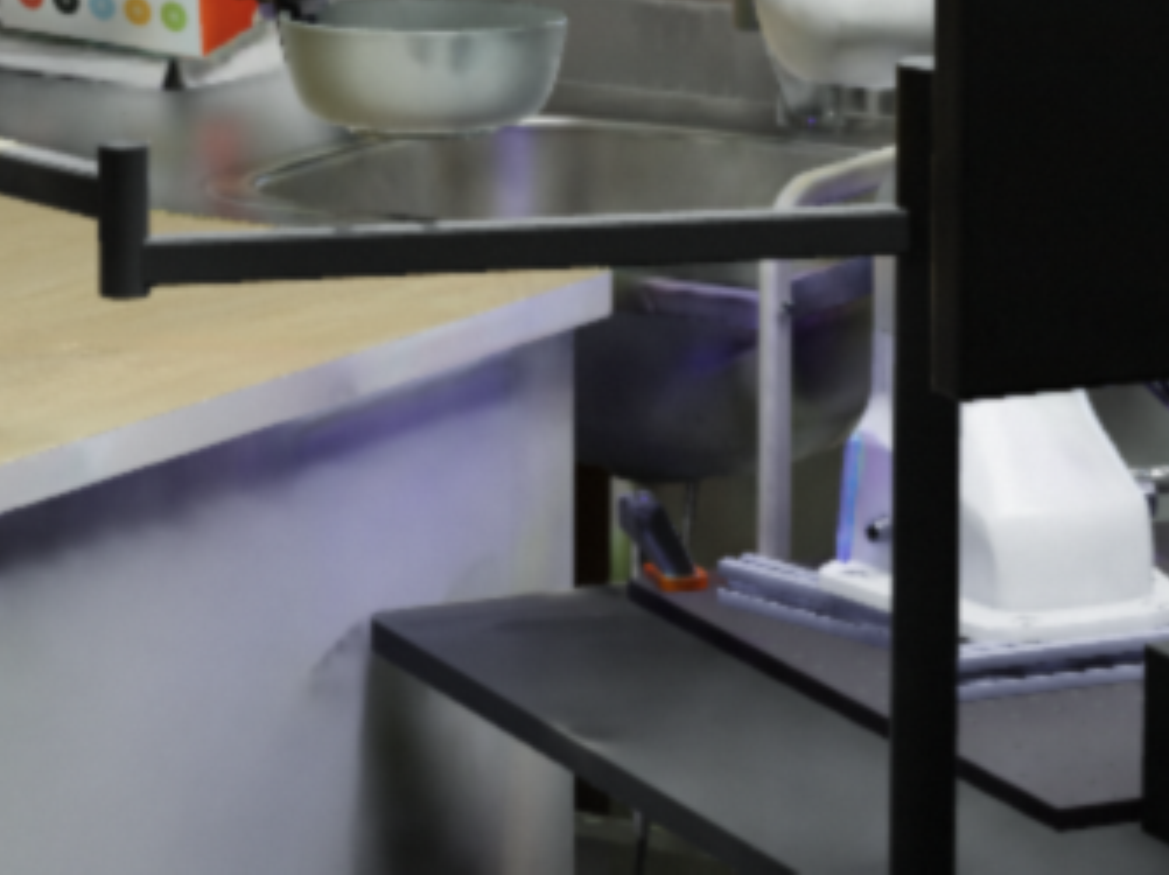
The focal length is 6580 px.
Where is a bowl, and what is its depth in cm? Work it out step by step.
Location: (432, 47)
Endpoints: (287, 68), (556, 68)
Apparent size = 556 - 287 = 269 px
Physical size ~ 16.3 cm
Depth = focal length * physical size / apparent size = 6580 * 16.3 / 269 = 398.7 cm
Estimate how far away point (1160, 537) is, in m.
3.904
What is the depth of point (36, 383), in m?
3.583
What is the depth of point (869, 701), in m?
3.499
